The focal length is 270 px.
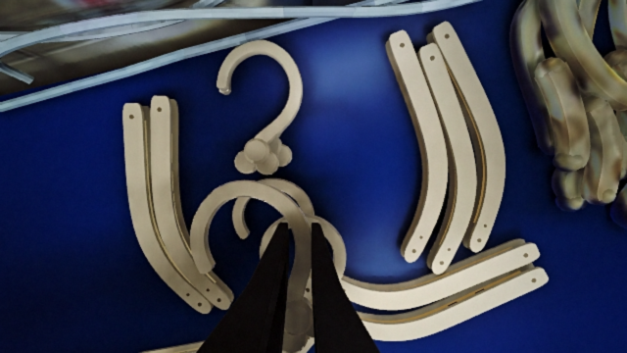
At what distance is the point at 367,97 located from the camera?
15.8cm

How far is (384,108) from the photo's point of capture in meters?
0.158

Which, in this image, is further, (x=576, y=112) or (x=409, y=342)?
(x=409, y=342)

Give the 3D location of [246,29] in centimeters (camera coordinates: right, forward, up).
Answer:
(-5.6, 22.5, 12.1)

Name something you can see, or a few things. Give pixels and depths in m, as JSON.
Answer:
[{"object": "white cable", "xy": [243, 13], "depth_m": 0.140}, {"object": "beige hanger hook", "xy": [301, 311], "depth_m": 0.106}, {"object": "off-white curved strip", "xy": [515, 256], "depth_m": 0.152}]

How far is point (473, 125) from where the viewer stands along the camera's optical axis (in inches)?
6.12

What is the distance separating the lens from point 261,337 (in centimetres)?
6.2

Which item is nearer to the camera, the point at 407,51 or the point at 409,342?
the point at 407,51

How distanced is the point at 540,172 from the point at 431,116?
76mm

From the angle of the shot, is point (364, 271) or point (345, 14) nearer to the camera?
point (345, 14)

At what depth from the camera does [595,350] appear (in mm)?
166

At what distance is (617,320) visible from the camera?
0.165m

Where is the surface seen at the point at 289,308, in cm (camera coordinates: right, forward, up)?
(-0.9, 10.6, -5.1)

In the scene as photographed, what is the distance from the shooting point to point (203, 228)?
107 mm

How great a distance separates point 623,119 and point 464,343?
157 mm

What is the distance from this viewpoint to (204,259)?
0.107m

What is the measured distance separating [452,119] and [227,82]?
124mm

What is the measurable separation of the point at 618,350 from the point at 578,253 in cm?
6.7
